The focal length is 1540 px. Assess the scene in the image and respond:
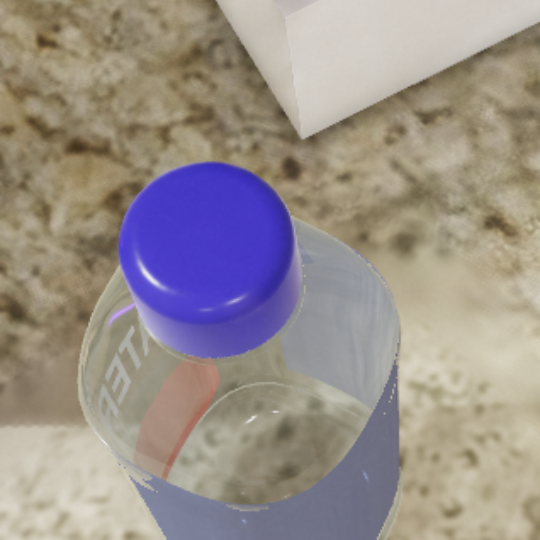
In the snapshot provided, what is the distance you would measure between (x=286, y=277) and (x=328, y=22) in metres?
0.177

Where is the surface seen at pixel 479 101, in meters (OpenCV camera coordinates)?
(0.065, -0.052, 0.477)

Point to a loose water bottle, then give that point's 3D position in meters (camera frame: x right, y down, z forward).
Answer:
[258, 501], at (-0.002, 0.045, 0.299)

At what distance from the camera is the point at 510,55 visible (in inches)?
18.99

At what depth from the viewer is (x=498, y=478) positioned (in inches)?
16.79

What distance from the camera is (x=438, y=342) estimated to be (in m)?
0.445

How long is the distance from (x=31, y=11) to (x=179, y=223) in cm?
25.6

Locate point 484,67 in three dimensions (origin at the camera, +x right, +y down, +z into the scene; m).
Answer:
(0.067, -0.063, 0.481)

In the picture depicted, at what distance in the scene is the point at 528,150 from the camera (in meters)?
0.468

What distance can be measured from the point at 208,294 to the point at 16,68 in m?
0.253

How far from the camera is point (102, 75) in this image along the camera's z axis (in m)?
0.491

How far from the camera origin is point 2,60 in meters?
0.496

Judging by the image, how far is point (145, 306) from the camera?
0.266 m

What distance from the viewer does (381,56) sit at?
1.496 feet
